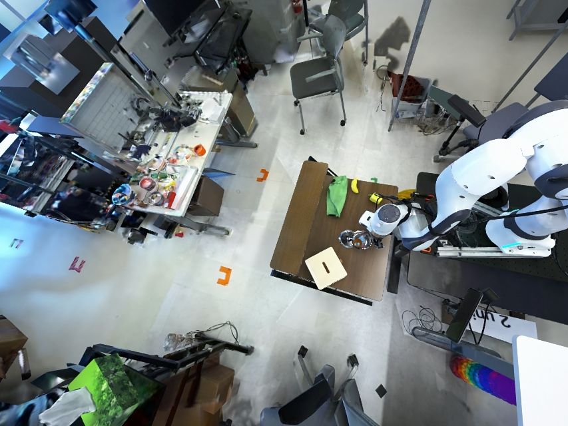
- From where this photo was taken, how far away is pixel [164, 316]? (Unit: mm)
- The camera is separated from pixel [164, 316] by 1916mm.
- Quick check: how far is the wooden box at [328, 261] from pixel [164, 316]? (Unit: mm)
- The distance of the wooden box at [328, 261] from pixel [164, 316] is about 1738mm.
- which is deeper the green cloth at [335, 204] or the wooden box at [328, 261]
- Ranking the green cloth at [335, 204] and the wooden box at [328, 261] by depth, the farther comes out as the green cloth.
